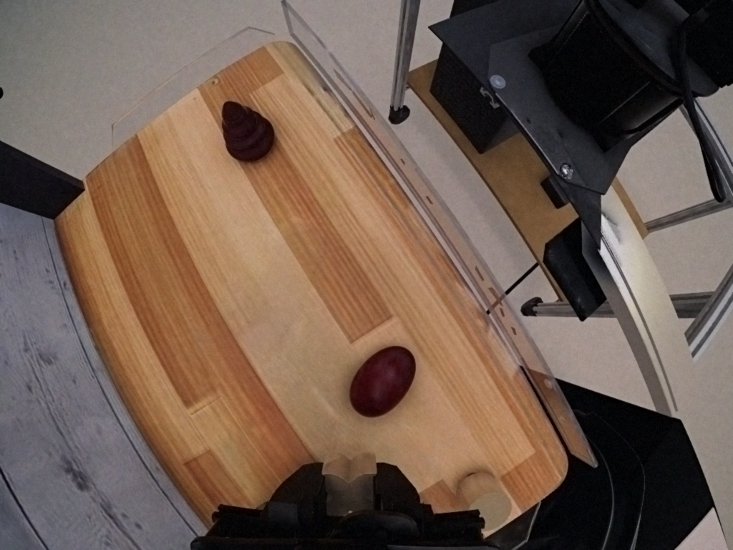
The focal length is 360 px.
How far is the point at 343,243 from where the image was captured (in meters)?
0.217

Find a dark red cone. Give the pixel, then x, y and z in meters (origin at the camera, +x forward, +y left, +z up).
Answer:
(249, 127), at (0.192, 0.069, 0.086)

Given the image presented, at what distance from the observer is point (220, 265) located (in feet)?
0.709

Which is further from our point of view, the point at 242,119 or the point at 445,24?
the point at 445,24

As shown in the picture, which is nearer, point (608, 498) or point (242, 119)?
point (242, 119)

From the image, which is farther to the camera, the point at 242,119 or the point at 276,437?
the point at 276,437

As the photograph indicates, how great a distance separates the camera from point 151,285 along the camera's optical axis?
0.706 feet

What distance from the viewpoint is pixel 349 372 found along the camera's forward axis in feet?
0.689

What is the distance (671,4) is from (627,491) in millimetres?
387

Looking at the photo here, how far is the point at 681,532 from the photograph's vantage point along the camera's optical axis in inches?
9.28

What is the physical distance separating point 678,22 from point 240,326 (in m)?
0.332

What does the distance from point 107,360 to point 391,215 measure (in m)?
0.227

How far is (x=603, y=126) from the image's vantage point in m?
0.183

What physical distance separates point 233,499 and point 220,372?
0.092m

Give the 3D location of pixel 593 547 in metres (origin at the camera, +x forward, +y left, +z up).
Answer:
(0.209, -0.201, -0.242)

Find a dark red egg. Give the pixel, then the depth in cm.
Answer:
(381,386), 19.4 cm

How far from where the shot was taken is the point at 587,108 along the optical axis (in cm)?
18.0

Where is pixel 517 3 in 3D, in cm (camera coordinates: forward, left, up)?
(20.9, -12.0, 21.4)

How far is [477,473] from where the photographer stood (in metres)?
0.203
